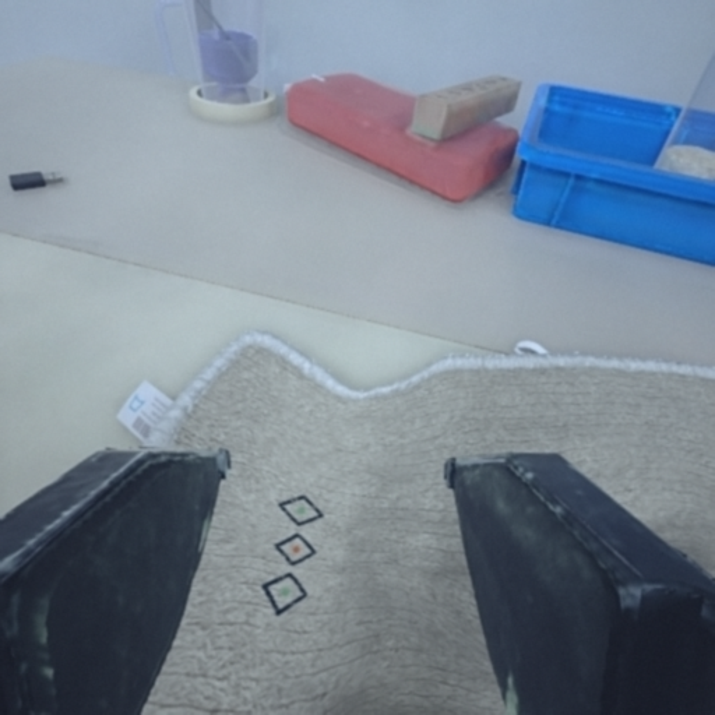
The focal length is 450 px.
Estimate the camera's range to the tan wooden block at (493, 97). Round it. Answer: Roughly 43cm.
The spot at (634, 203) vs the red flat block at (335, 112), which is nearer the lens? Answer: Looks like the spot at (634, 203).
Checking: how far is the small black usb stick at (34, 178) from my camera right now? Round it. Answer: 35cm from the camera.
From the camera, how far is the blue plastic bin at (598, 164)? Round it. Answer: It's 33cm away.
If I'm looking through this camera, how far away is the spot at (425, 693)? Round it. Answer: About 13cm.
